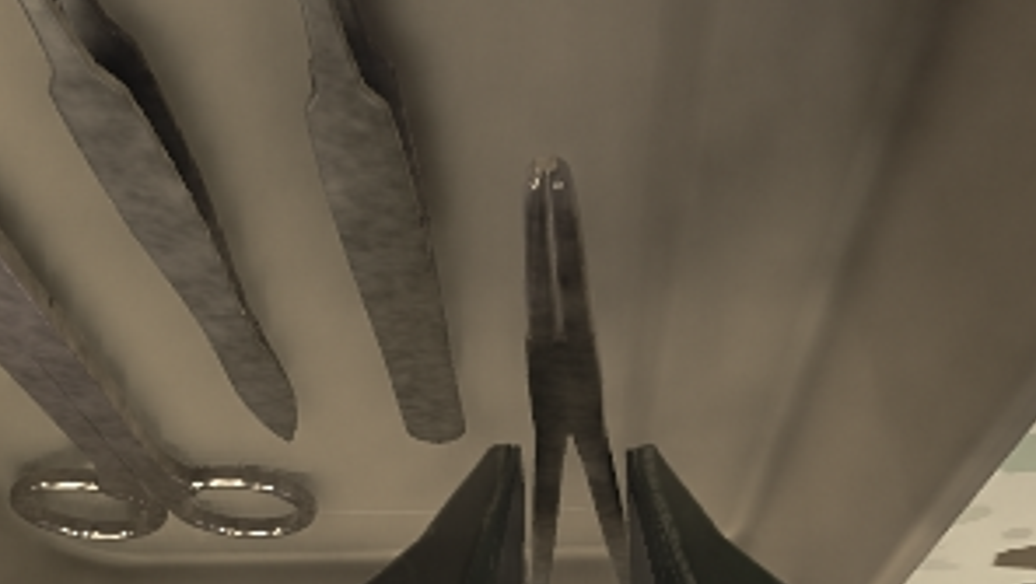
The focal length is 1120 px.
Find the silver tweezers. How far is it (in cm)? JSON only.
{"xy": [208, 281], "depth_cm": 14.2}
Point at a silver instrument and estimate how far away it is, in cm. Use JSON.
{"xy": [386, 243], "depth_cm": 13.6}
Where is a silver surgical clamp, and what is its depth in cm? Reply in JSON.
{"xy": [572, 389], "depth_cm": 11.1}
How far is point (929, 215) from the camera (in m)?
0.125
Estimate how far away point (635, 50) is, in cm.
11.7
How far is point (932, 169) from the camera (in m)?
0.123
